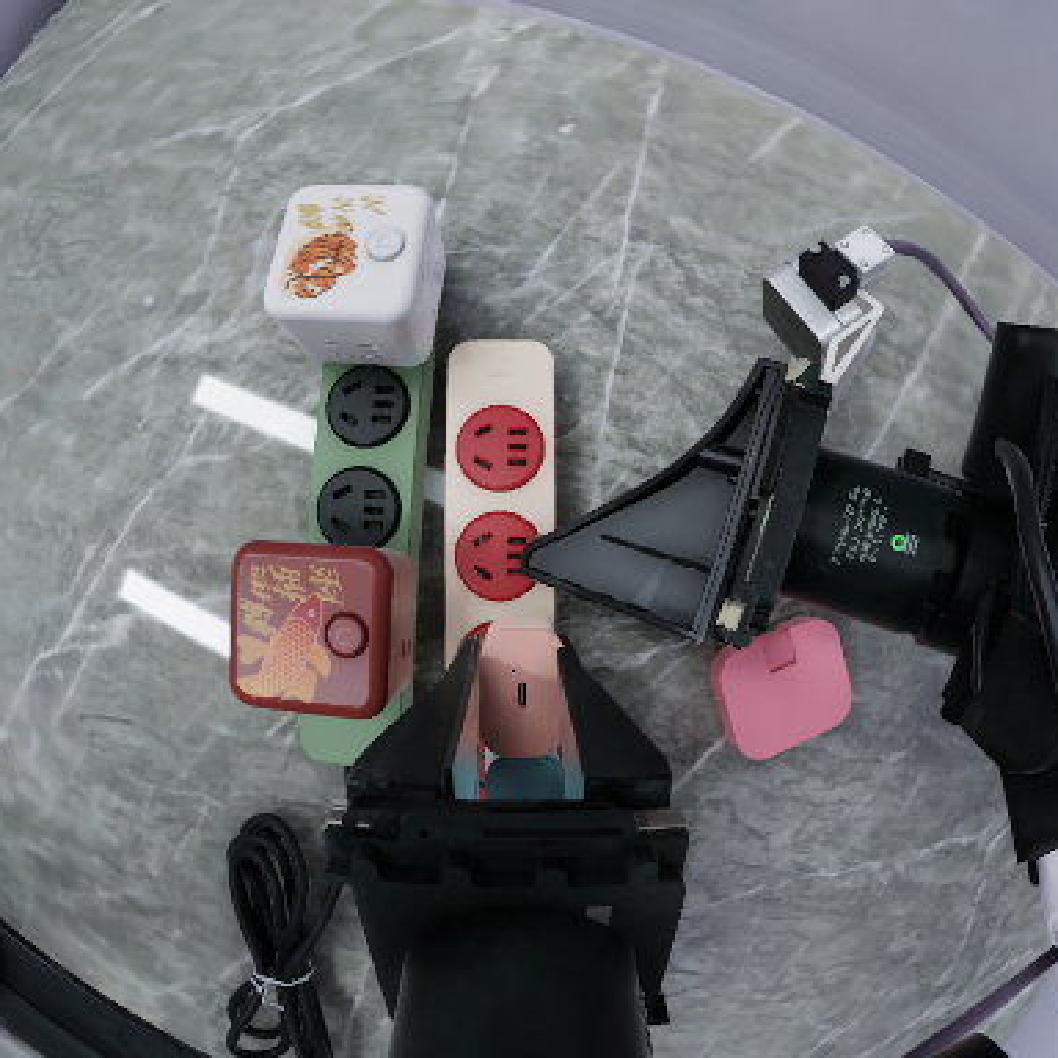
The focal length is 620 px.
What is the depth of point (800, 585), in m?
0.19
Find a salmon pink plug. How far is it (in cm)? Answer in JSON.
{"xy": [513, 712], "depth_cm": 19.3}
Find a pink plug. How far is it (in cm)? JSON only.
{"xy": [800, 681], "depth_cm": 26.6}
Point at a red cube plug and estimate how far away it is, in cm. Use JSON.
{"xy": [348, 618], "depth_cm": 18.8}
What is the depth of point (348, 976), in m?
0.27
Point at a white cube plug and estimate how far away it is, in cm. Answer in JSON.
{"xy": [320, 290], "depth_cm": 19.6}
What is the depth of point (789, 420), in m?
0.19
